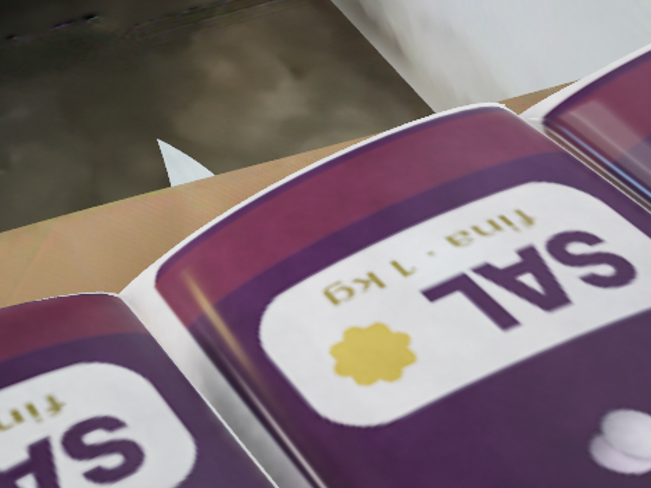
### How far does the surface at (428, 107) lie from the point of view of this shot?
The estimated depth of the surface at (428, 107) from the camera is 749 mm.

### Estimate how far from the lens the surface at (120, 97) is.
In camera coordinates, the surface at (120, 97) has a depth of 738 mm.

### So how far away from us is the surface at (582, 473) in this picture?
The camera depth at the surface at (582, 473) is 287 mm.

### Is the surface at (81, 271) or is the surface at (374, 232) the farther one from the camera?
Seen from the camera, of the surface at (81, 271) and the surface at (374, 232) the further one is the surface at (81, 271).

### depth of the surface at (499, 442)
The depth of the surface at (499, 442) is 295 mm.

### Need depth of the surface at (590, 308) from the camera.
The surface at (590, 308) lies at roughly 321 mm from the camera.

